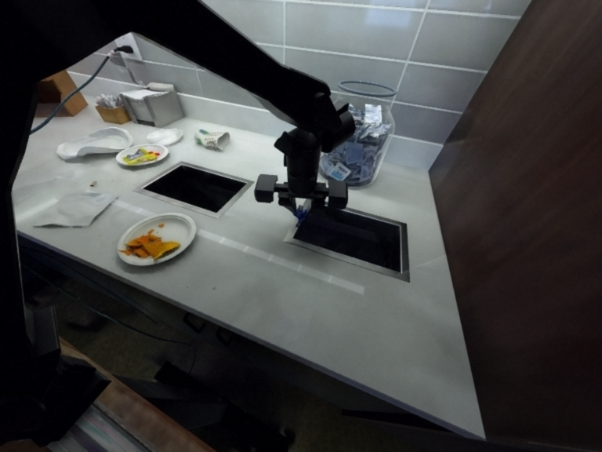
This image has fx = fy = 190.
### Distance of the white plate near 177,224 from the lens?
18.3 inches.

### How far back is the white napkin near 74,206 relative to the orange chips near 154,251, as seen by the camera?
3.0 inches.

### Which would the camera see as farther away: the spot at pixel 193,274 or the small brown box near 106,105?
The small brown box near 106,105.

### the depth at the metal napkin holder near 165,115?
33.3 inches.

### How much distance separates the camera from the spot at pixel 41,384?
7.0 inches.

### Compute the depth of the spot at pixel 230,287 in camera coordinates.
14.5 inches.

